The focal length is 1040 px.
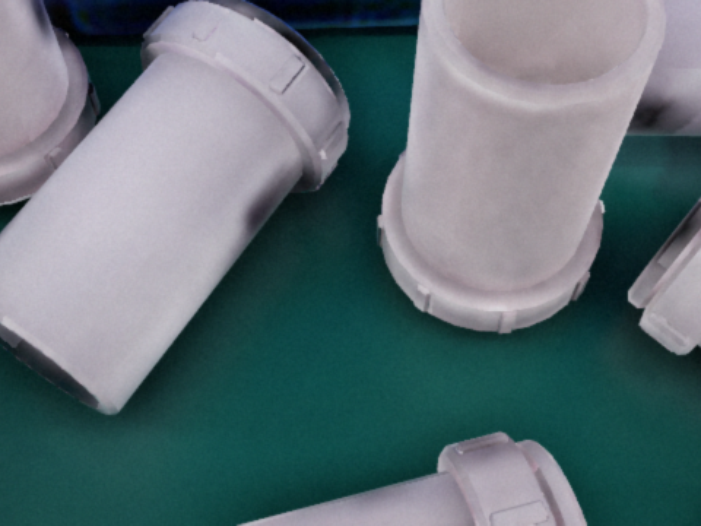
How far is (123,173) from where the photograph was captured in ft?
0.40

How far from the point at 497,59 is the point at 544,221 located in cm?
2.2

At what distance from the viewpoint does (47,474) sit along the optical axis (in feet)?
0.43

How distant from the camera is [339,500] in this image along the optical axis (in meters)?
0.11

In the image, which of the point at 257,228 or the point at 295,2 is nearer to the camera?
the point at 257,228

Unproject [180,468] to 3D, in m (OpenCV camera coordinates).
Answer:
(-0.022, 0.026, 0.133)

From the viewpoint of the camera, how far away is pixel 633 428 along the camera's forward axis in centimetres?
13.6

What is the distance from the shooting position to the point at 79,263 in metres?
0.12

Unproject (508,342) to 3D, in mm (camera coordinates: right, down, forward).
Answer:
(22, 11, 141)

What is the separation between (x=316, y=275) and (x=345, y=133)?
22mm

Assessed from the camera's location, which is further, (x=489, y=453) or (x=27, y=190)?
(x=27, y=190)

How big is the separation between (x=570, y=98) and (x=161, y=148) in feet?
0.17

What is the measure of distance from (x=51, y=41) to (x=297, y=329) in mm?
50

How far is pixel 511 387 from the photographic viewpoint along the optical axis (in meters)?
0.14

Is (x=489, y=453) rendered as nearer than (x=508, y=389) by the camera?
Yes

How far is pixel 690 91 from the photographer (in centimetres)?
13.9

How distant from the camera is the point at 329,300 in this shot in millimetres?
144
